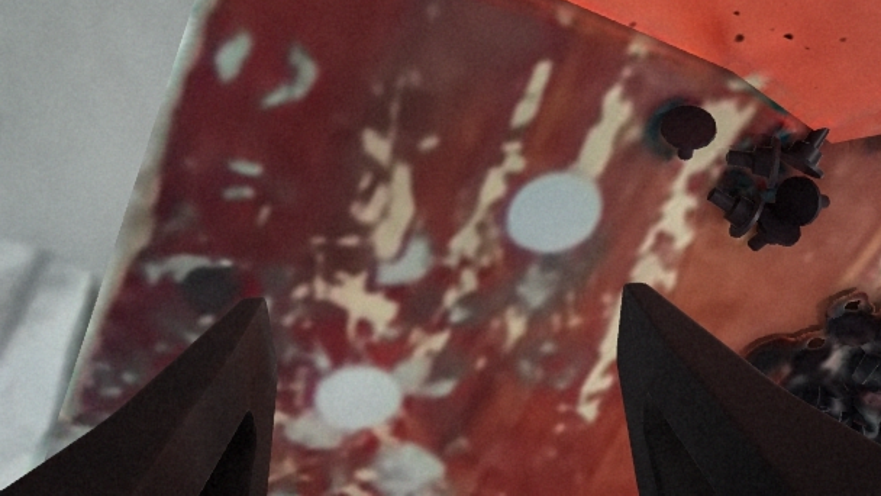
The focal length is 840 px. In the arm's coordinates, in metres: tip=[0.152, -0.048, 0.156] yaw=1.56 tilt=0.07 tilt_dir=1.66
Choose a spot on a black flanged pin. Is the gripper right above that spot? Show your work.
Black flanged pin: pixel (770, 158)
Where the gripper would land: (407, 31)
Gap right in the picture: about 0.094 m
Gap up in the picture: about -0.038 m
Picture right, in the arm's axes = (cos(yaw), sin(yaw)) = (cos(1.56), sin(1.56)) = (0.011, 1.000)
Picture up, in the arm's axes = (-sin(yaw), cos(yaw)) = (-1.000, 0.011)
Move = gap right * picture right + gap up * picture up = 0.094 * (0.011, 1.000) + (-0.038) * (-1.000, 0.011) = (0.039, 0.094) m
Goal = tip + move = (0.152, -0.048) + (0.039, 0.094) = (0.191, 0.046) m
Length of the move = sqrt(0.039^2 + 0.094^2) = 0.102 m
Lined up (within 0.02 m)? 0.102 >= 0.02, so no
